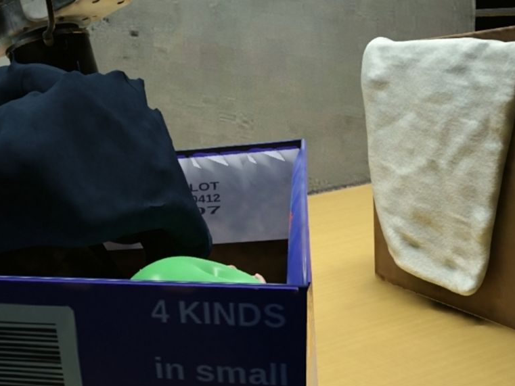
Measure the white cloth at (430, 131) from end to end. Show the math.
Real size ≈ 23.0 cm
Opposite edges: (403, 269), (449, 39)
Apparent size = √((449 − 403)² + (269 − 39)²) = 235 px
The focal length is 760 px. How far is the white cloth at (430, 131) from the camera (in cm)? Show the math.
Distance = focal length × real size / apparent size = 760 × 23.0 / 235 = 74.4 cm
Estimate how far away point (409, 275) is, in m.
0.836
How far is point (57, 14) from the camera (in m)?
0.627
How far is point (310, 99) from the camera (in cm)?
124.9
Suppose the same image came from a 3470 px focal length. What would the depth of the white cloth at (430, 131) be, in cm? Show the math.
Distance = focal length × real size / apparent size = 3470 × 23.0 / 235 = 339.6 cm
